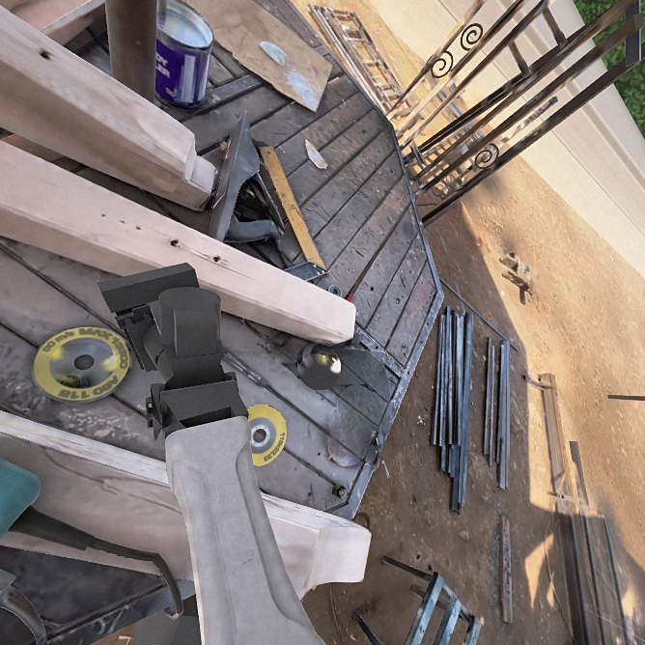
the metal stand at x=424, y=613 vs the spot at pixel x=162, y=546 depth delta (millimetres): 670
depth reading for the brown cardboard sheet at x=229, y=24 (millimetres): 760
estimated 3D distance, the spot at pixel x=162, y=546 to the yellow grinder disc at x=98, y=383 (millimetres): 245
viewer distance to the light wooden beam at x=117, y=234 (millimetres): 391
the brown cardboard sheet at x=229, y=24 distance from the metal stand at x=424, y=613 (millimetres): 1863
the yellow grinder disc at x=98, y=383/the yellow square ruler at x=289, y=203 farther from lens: yellow square ruler
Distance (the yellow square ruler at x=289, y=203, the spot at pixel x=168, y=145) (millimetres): 277
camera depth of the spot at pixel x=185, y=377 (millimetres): 300
